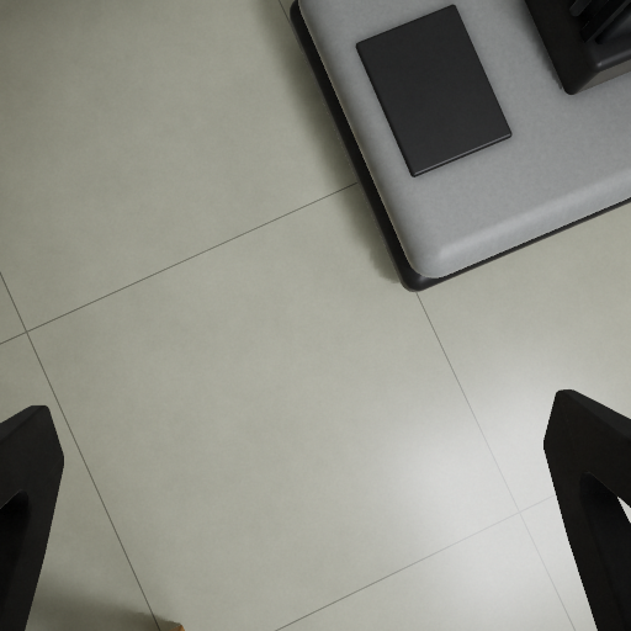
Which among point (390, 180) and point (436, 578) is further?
point (436, 578)

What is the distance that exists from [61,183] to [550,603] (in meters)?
1.046

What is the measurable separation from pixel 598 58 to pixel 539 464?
0.612 meters

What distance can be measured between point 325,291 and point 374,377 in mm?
161

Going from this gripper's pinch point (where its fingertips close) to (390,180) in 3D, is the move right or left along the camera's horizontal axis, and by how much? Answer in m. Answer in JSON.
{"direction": "right", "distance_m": 0.104}

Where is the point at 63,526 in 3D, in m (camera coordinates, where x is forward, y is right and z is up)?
(0.988, -0.400, -0.336)

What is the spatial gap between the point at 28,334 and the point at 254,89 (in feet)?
1.782

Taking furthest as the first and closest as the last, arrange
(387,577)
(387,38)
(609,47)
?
(387,577) → (387,38) → (609,47)

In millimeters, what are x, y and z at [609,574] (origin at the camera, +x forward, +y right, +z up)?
(95, 45, -40)

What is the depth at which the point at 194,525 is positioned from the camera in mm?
994

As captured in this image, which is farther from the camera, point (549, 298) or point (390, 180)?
point (549, 298)

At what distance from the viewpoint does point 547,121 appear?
0.851 metres

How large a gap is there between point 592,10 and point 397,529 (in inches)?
30.84

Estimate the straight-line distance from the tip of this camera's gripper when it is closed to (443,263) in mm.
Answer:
759

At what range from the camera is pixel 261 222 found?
102.1cm

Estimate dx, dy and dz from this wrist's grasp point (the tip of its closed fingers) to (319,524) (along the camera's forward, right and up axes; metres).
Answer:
(0.887, 0.009, -0.316)

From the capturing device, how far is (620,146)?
0.852 m

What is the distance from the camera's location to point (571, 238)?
103.6cm

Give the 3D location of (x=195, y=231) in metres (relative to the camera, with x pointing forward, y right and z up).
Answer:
(1.017, -0.196, 0.138)

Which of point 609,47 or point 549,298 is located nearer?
point 609,47

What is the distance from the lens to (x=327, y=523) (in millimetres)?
1001

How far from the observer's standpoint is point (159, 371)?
3.296 ft

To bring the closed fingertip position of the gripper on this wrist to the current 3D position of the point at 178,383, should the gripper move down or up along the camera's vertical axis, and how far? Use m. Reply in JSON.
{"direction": "down", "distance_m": 0.091}

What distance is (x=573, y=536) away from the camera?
105mm

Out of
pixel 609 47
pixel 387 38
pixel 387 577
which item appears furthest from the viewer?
pixel 387 577

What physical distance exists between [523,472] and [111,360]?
0.692 meters

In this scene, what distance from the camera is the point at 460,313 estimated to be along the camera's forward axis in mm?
1024
